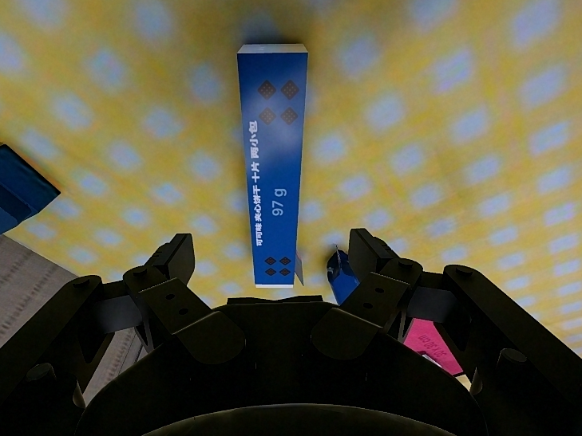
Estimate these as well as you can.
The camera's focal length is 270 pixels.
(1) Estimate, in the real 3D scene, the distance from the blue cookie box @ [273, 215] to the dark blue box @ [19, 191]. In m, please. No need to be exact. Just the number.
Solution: 0.25
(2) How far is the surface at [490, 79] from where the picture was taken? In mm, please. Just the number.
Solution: 239
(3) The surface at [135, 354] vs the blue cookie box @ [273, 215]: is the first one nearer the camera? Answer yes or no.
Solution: No.
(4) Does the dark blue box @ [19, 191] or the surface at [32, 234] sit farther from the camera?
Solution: surface at [32, 234]
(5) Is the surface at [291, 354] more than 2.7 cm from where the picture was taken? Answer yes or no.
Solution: Yes.
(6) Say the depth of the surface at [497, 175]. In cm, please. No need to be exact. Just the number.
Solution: 30
